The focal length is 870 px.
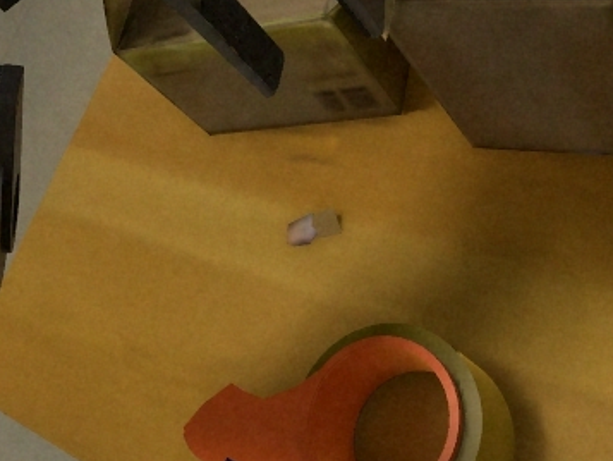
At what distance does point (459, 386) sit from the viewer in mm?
398

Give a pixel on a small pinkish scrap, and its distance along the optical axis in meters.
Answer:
(323,226), 0.524 meters

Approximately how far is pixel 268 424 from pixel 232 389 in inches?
1.17

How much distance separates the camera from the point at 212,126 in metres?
0.593

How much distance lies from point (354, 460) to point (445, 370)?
87 mm

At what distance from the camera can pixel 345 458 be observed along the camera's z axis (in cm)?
44.4

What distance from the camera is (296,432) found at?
0.423m

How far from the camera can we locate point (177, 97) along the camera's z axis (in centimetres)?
56.3

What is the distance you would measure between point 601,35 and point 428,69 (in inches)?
3.68

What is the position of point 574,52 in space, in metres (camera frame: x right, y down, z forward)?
(0.114, -0.076, 0.379)

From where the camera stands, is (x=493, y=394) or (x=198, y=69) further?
(x=198, y=69)

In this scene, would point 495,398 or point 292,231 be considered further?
point 292,231

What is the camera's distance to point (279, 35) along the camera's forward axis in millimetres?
476

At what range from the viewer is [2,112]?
27.7cm

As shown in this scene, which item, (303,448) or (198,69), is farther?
(198,69)

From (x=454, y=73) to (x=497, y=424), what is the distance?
167mm

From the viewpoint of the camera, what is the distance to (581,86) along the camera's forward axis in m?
0.404

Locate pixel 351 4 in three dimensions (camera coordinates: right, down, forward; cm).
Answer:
(1.5, -7.9, 30.4)
